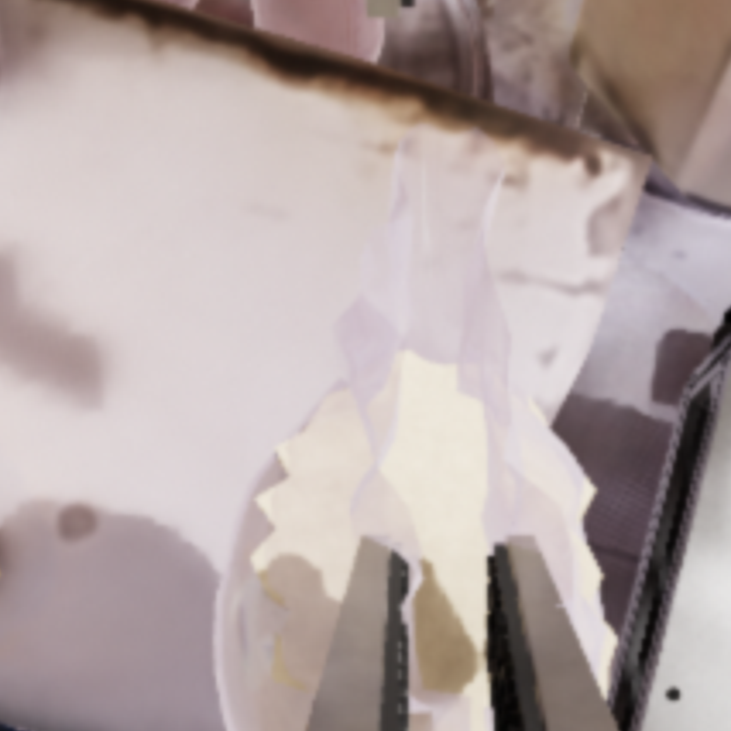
depth check: point (523, 684) beyond point (430, 39)? True or false?
False
Determine whether point (441, 56) or point (729, 108) is closer to the camera. Tell me briefly.
Closer: point (441, 56)
Estimate how far from the lens point (341, 708) is. Report lengths in cm. Tell me briefly.
Maybe 12.8 cm.
Find the real distance, not the image one, between point (729, 108) and point (523, 684). Report lengths in cm. Tell me briefly.
Just about 97.0 cm.
Calculate the distance from point (341, 708) to point (441, 56). Report lengths in cm. Tell me briefly.
approx 77.1 cm
